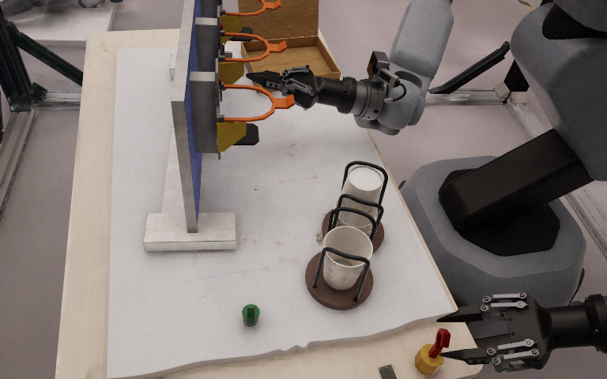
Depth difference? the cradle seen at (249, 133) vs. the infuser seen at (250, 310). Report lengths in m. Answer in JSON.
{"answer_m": 0.110}
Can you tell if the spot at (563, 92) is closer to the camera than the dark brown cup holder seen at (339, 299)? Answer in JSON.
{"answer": false}
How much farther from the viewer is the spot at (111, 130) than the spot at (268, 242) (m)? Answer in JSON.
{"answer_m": 0.174}
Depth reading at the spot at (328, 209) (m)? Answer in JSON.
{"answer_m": 0.865}
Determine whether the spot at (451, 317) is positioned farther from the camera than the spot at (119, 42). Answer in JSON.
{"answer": false}
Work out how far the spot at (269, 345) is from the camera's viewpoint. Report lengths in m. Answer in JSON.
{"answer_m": 0.686}
